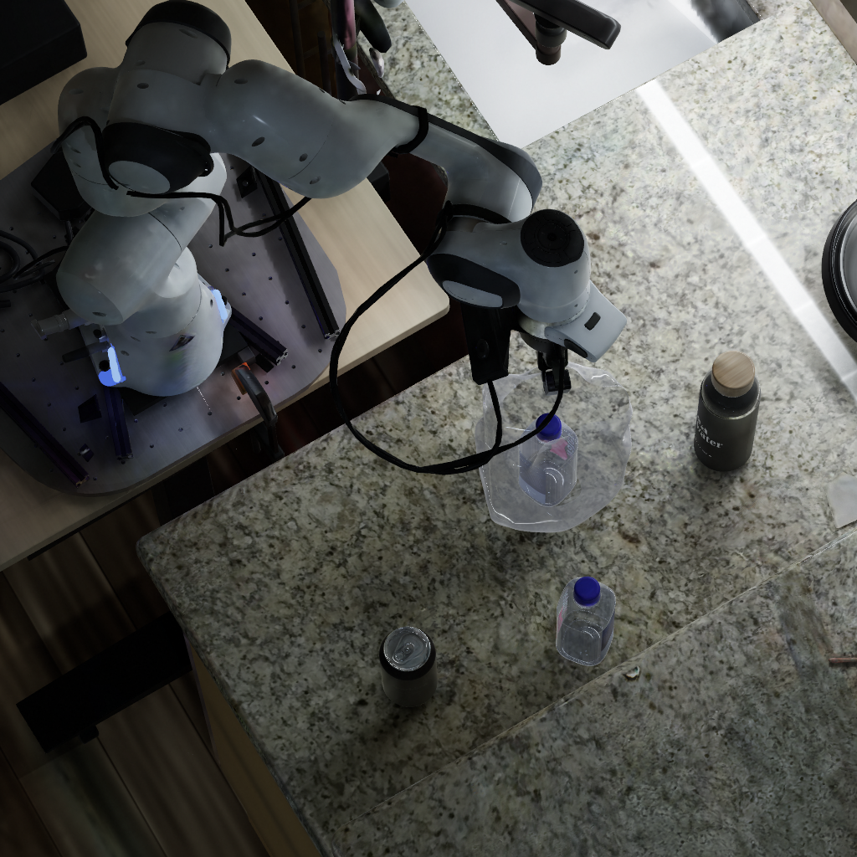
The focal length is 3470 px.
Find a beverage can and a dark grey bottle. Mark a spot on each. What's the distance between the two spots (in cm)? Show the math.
Beverage can: at (408, 670), depth ~ 399.6 cm
Dark grey bottle: at (720, 446), depth ~ 414.2 cm
Gap across the image ~ 45.2 cm
Depth gap = 414.2 - 399.6 = 14.6 cm
Total distance = sqrt(gap across the image**2 + depth gap**2) = sqrt(45.2**2 + 14.6**2) = 47.5 cm
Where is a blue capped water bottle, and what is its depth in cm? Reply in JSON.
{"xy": [582, 639], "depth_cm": 403.6}
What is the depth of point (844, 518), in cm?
418.8
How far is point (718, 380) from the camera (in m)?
4.016
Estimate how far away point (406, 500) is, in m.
4.213
